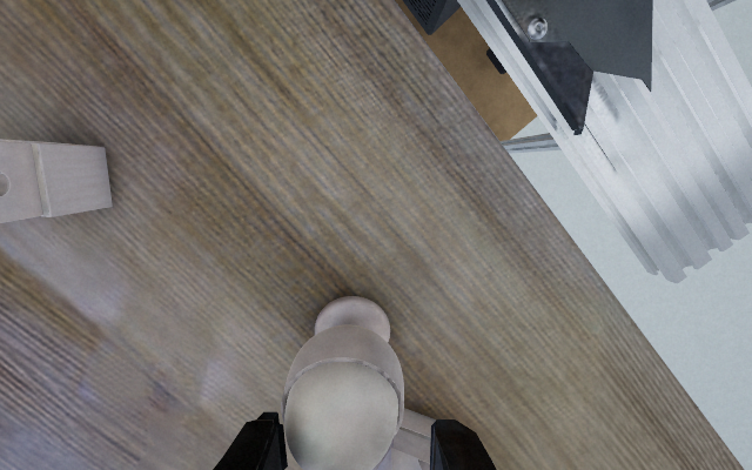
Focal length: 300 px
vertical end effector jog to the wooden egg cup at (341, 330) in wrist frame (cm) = 2.5 up
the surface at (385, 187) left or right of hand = right
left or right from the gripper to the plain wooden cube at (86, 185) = left
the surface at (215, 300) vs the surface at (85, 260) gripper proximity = surface at (215, 300)
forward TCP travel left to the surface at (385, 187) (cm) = 7.1
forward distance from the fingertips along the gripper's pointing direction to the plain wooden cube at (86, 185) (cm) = 5.6
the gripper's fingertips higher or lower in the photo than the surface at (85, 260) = lower
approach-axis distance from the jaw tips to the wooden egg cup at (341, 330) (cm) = 2.8
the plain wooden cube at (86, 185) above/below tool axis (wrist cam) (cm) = 8.3 up
